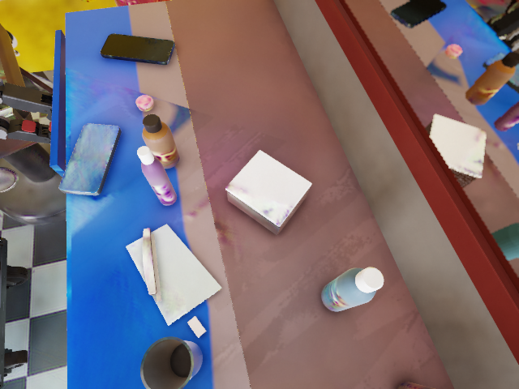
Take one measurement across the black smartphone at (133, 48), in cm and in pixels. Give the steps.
Real size: about 16.9 cm
Endpoints: (103, 45), (172, 53)
Size in pixels = sqrt((172 - 103)^2 + (53 - 45)^2) = 69 px
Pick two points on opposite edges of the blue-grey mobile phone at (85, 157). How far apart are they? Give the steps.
Real size: about 7.9 cm
Endpoints: (72, 153), (110, 165)
Size in pixels = sqrt((110 - 72)^2 + (165 - 153)^2) = 40 px
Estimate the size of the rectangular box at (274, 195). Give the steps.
Real size: about 12.1 cm
Endpoints: (240, 171), (295, 210)
Size in pixels = sqrt((295 - 240)^2 + (210 - 171)^2) = 67 px
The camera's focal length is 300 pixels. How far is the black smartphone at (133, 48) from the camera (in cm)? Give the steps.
Distance from the camera = focal length * real size / size in pixels = 300 * 16.9 / 69 = 73.5 cm
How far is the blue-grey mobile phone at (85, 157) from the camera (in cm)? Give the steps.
Distance from the camera = focal length * real size / size in pixels = 300 * 7.9 / 40 = 59.2 cm
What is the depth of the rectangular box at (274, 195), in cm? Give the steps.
Distance from the camera = focal length * real size / size in pixels = 300 * 12.1 / 67 = 54.2 cm
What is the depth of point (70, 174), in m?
0.567
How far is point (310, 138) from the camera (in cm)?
64.5
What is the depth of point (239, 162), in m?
0.611
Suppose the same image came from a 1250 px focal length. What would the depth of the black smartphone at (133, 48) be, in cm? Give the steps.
Distance from the camera = focal length * real size / size in pixels = 1250 * 16.9 / 69 = 306.2 cm
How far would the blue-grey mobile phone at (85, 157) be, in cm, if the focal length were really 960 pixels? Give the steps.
Distance from the camera = focal length * real size / size in pixels = 960 * 7.9 / 40 = 189.6 cm
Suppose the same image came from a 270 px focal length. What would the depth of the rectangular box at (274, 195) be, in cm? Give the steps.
Distance from the camera = focal length * real size / size in pixels = 270 * 12.1 / 67 = 48.8 cm
